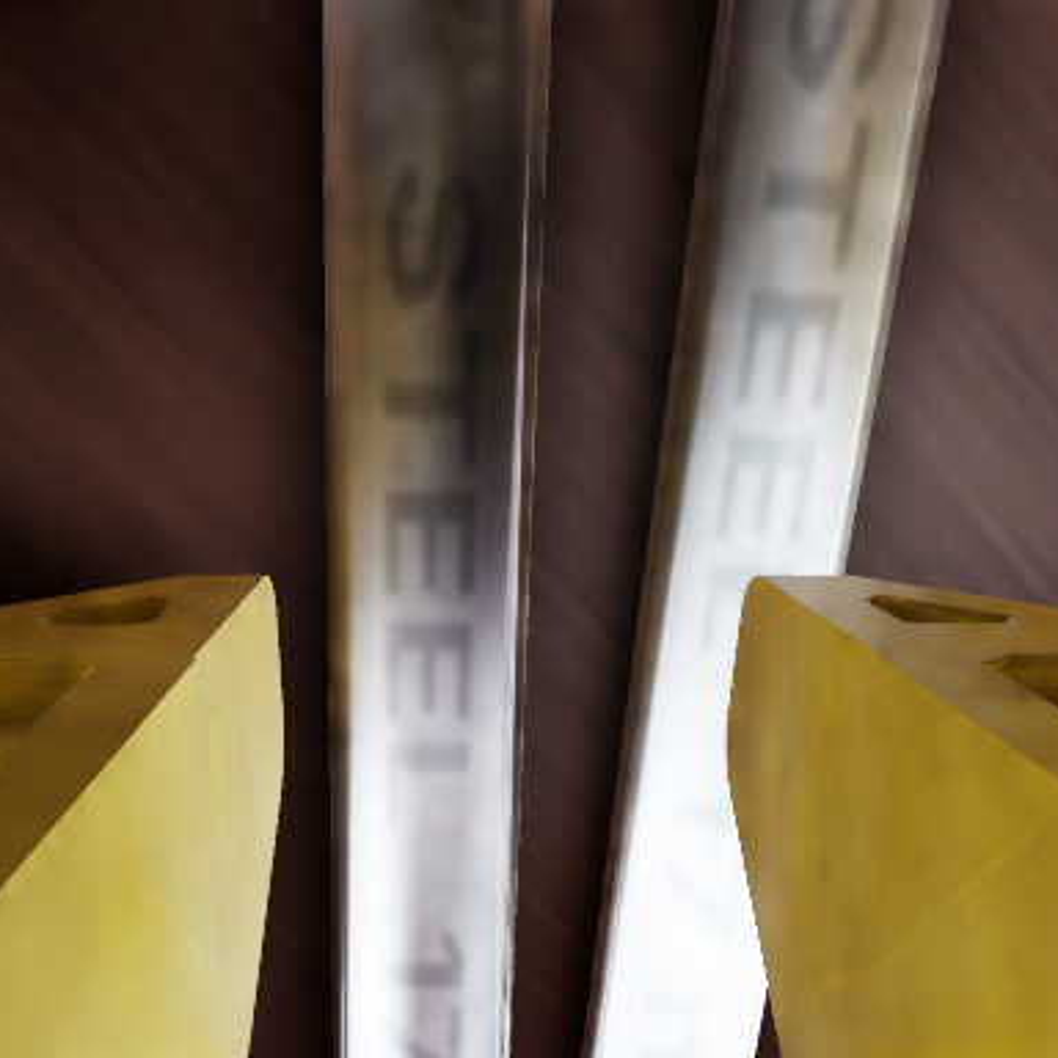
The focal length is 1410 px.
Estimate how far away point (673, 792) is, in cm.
10.5
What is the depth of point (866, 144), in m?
0.089
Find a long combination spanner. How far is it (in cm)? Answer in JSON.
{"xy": [420, 910], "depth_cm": 10.3}
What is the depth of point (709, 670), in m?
0.102
